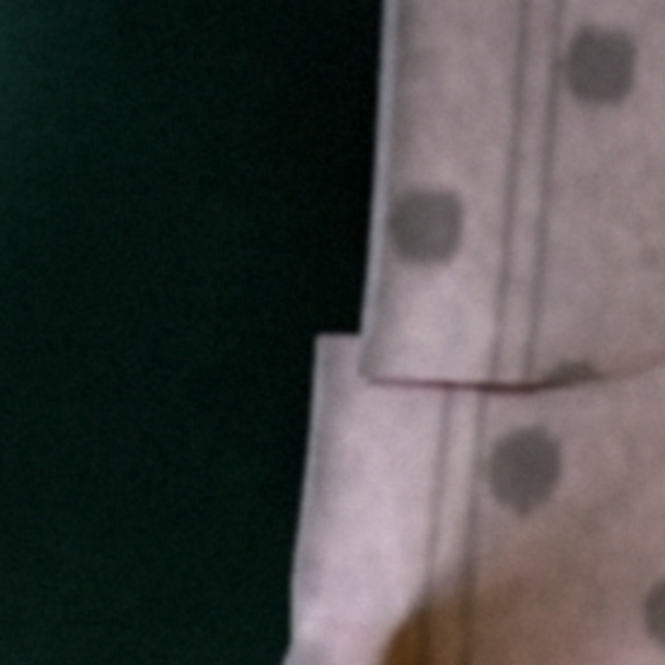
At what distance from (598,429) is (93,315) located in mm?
298

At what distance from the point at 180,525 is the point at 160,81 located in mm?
177

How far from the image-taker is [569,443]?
0.340ft

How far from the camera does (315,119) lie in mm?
379

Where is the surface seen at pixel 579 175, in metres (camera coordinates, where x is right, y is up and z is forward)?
(0.027, 0.017, 0.107)

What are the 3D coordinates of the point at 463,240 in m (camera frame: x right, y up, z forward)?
(0.014, 0.010, 0.105)

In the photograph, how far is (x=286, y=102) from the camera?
14.94 inches

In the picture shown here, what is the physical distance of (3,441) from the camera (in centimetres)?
37.1

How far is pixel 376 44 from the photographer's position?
38.1 cm

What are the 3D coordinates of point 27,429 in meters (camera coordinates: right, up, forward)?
(-0.124, -0.040, 0.372)

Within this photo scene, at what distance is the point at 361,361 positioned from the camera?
0.103m

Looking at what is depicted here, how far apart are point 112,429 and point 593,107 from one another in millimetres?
297

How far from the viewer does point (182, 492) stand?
0.372 metres

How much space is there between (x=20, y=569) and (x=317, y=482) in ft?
1.011

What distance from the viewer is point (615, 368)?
0.106m

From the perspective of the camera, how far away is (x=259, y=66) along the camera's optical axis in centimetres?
38.0
